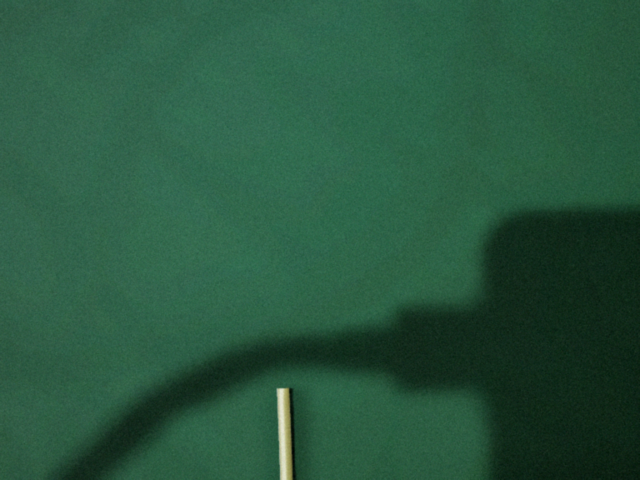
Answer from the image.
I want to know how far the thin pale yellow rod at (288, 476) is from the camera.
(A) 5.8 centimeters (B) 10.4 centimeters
(B)
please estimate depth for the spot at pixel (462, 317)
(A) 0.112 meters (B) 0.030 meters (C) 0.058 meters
(A)
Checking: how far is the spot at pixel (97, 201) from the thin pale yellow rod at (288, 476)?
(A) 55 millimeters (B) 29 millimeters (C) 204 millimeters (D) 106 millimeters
(A)
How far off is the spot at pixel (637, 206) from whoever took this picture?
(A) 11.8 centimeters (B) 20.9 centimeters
(A)
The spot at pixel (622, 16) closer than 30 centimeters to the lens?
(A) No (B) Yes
(B)
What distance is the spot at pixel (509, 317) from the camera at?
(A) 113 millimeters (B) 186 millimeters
(A)
